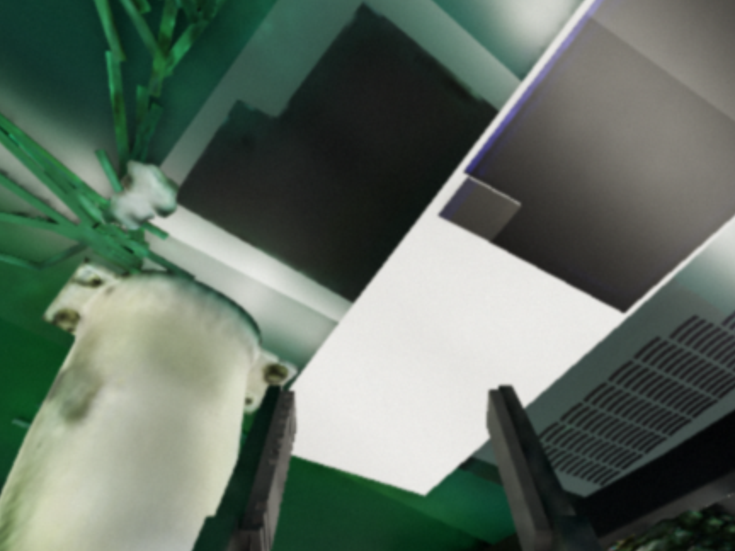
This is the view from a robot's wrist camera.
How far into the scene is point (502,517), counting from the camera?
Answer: 0.380 metres
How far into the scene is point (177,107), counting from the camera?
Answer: 0.208 metres
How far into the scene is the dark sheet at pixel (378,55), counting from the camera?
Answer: 0.198 metres
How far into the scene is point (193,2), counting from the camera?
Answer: 0.185 metres
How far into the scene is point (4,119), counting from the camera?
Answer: 0.206 metres
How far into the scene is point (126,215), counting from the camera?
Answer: 0.228 metres
